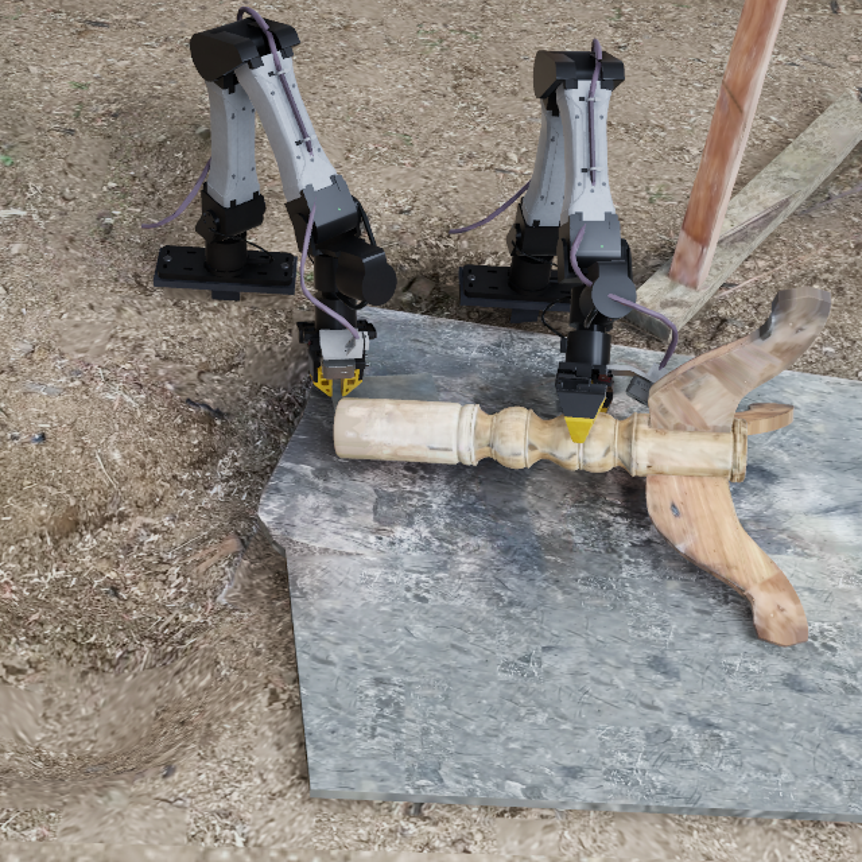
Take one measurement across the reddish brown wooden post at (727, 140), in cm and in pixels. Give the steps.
Real span ~ 5.8 cm
Endpoints: (707, 135), (745, 146)
Span in the image = sqrt((745 - 707)**2 + (146 - 135)**2) = 40 px
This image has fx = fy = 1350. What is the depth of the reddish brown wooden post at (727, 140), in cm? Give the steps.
Distance = focal length * real span / span in the image = 1350 * 5.8 / 40 = 195.8 cm
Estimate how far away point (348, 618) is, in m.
1.600
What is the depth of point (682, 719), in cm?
154.2
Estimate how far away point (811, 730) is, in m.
1.548
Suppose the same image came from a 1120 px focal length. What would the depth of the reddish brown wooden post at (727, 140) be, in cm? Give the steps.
Distance = focal length * real span / span in the image = 1120 * 5.8 / 40 = 162.4 cm
